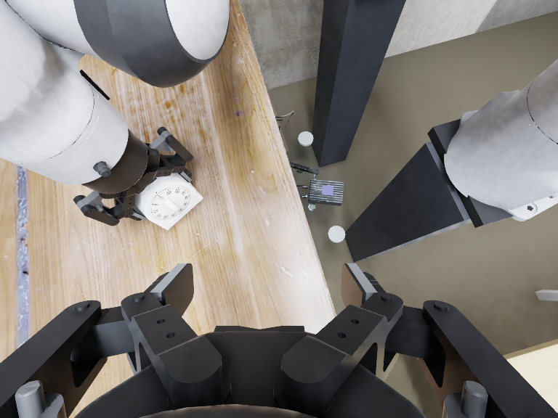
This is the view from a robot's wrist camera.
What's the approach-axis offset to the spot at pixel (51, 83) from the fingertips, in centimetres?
I'd say 4.0 centimetres.
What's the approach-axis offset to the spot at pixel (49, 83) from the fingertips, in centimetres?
I'd say 3.8 centimetres.
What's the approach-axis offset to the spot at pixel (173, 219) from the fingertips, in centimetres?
I'd say 26.8 centimetres.
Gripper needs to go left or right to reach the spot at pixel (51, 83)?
Left!
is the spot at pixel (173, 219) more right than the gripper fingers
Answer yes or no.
no
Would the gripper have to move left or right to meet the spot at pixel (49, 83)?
From what I can see, left.
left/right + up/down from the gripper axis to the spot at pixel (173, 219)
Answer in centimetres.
It's 16.2 centimetres left and 2.6 centimetres down.
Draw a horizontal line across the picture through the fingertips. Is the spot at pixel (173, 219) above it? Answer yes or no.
Yes.
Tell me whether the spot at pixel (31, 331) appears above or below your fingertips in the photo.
The spot at pixel (31, 331) appears below the fingertips in the photo.
